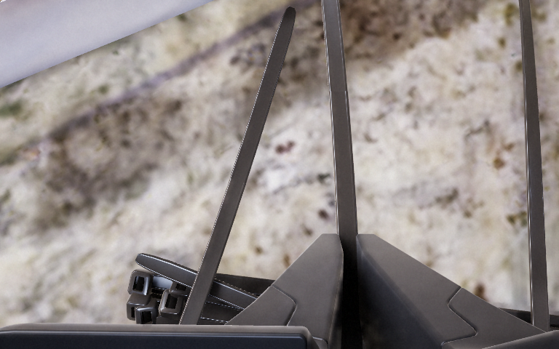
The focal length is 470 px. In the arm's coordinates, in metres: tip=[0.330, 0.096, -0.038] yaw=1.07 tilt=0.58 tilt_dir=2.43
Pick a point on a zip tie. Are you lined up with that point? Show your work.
Zip tie: at (542, 301)
Where the gripper would land: (319, 263)
Gap right in the picture ≈ 0.060 m
Gap up in the picture ≈ -0.010 m
Picture right, in the arm's axes = (cos(yaw), sin(yaw)) = (cos(1.07), sin(1.07)) = (0.480, 0.877)
Picture up, in the arm's axes = (-sin(yaw), cos(yaw)) = (-0.877, 0.480)
Move = gap right · picture right + gap up · picture up = 0.060 · (0.480, 0.877) + (-0.010) · (-0.877, 0.480) = (0.038, 0.048) m
Target = tip + move = (0.330, 0.096) + (0.038, 0.048) = (0.368, 0.144) m
Length of the move = √(0.038² + 0.048²) = 0.061 m
Lined up (within 0.02 m)? 0.061 ≥ 0.02, so no
